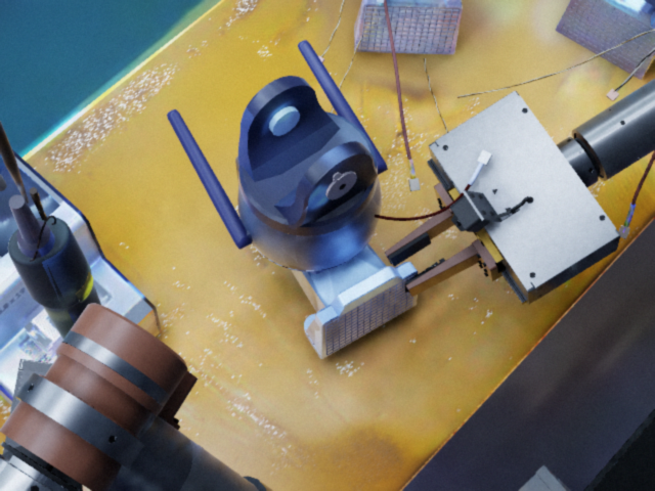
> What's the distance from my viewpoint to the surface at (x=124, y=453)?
~50.8 cm.
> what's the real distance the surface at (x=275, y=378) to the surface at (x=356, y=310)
~10.2 cm.
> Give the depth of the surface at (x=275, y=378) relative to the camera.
~94.1 cm.
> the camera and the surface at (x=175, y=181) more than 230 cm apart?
No.
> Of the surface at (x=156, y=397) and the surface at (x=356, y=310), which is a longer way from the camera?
The surface at (x=356, y=310).
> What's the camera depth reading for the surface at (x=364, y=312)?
~90.2 cm.
